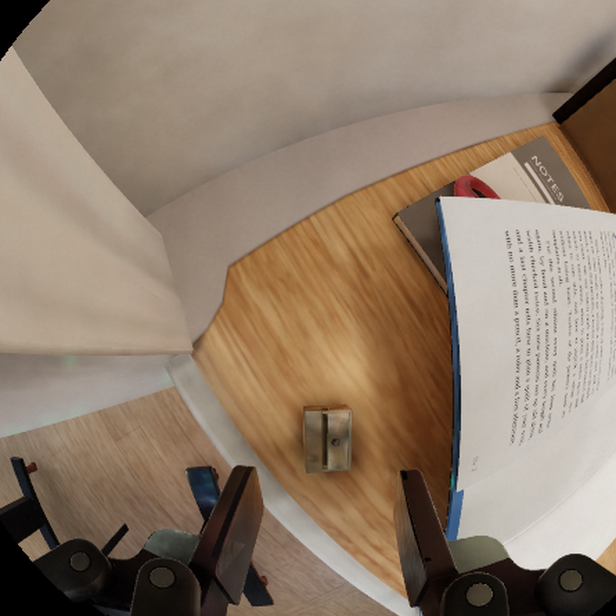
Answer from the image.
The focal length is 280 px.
forward end effector travel left to the open book near (548, 402) (centimetres): 1.3
sideways alignment to the open book near (548, 402) (centimetres; use signs: + is right): +8.3
fingertip distance (the pencil sharpener near (330, 446)) (centimetres): 3.6
